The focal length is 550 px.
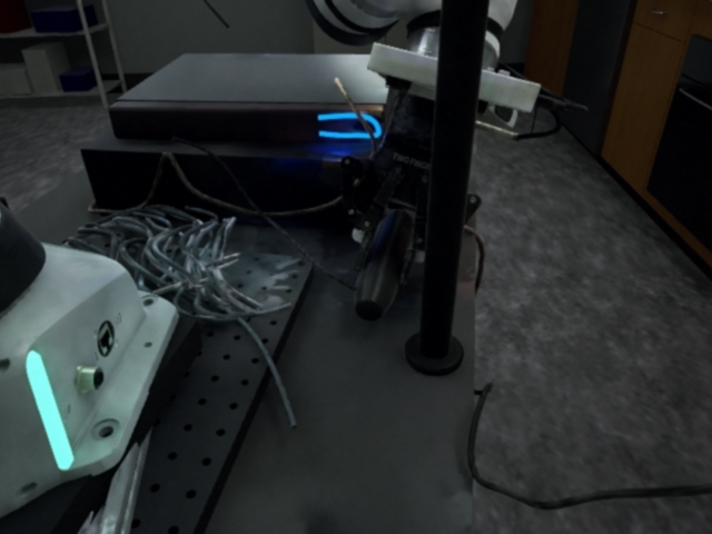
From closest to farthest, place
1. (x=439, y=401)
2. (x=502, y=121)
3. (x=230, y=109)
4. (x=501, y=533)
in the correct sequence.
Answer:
(x=439, y=401) → (x=502, y=121) → (x=230, y=109) → (x=501, y=533)

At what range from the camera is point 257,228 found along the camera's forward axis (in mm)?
676

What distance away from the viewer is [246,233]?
0.667 meters

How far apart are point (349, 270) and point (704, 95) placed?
5.894 ft

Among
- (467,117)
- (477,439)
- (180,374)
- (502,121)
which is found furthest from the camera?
(477,439)

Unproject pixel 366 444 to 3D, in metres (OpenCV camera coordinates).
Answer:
(0.008, 0.131, 0.402)

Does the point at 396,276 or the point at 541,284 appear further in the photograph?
the point at 541,284

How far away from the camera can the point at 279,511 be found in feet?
1.174

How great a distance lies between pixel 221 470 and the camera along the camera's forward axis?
366 millimetres

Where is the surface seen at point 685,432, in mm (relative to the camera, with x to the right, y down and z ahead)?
(839, 420, 1412)

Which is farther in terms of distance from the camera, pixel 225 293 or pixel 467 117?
pixel 225 293

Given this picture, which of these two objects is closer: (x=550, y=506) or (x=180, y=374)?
(x=550, y=506)

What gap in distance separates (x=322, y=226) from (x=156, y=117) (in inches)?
9.48

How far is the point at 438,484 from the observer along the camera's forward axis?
0.374 m

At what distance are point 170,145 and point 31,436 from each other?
45.1 centimetres

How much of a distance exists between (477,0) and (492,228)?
210.5cm

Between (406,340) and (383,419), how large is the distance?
0.085 metres

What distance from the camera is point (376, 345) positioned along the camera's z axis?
493 millimetres

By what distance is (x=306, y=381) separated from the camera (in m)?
0.457

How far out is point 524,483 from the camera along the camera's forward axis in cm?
129.0

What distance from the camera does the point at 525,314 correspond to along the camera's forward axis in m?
1.838

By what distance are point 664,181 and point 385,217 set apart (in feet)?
6.238

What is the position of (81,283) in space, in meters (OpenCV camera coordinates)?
(-0.170, 0.010, 0.333)
